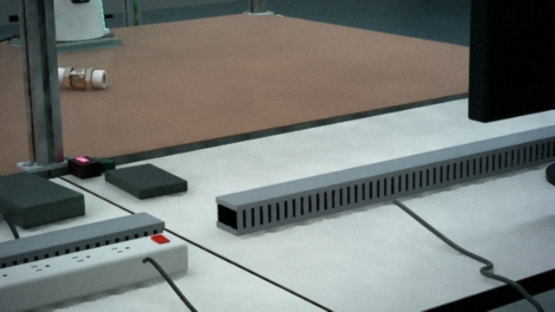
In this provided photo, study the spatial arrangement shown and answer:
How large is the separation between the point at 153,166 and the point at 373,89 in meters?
0.673

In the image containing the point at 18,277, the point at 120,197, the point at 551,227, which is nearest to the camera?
the point at 18,277

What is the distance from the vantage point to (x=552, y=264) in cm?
135.0

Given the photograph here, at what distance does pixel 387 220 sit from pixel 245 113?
63.7 cm

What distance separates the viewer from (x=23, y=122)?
6.780ft

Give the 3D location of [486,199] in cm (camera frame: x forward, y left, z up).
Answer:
(159.9, -28.0, -5.9)

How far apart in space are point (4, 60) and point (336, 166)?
1.173 meters

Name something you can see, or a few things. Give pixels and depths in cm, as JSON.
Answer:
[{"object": "pipe fitting", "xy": [83, 80], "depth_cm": 232.9}, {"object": "small black box", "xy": [79, 167], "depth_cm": 173.4}]

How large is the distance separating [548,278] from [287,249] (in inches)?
12.01

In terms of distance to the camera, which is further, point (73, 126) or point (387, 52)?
point (387, 52)

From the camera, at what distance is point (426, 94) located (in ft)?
7.313

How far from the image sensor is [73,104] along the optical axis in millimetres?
2207

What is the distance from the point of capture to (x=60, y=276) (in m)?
1.259

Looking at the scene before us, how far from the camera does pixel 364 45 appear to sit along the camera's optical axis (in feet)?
9.155

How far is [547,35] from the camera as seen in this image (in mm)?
1485

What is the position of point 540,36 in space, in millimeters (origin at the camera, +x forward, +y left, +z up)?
(1479, -326, 148)

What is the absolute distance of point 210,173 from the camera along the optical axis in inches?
69.16

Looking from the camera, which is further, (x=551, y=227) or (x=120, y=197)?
(x=120, y=197)
